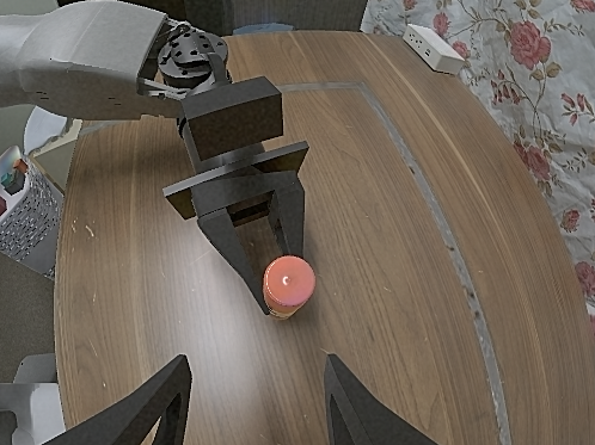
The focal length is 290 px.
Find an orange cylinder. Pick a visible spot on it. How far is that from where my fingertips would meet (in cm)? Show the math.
Where the fingertips would meet: pixel (255, 367), depth ~ 10.4 cm
Orange cylinder: pixel (296, 274), depth ~ 14.7 cm
Forward = object depth - fingertip depth = 14.7 - 10.4 = 4.3 cm
Right of the fingertips ~ 1.8 cm
Down from the fingertips ~ -3.3 cm
Distance = sqrt(forward**2 + right**2 + down**2) = sqrt(4.3**2 + 1.8**2 + (-3.3)**2) = 5.7 cm
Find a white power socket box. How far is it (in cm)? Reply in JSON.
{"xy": [423, 44], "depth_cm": 43.2}
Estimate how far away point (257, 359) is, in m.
0.247
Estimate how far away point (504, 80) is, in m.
0.325
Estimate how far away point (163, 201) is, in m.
0.305
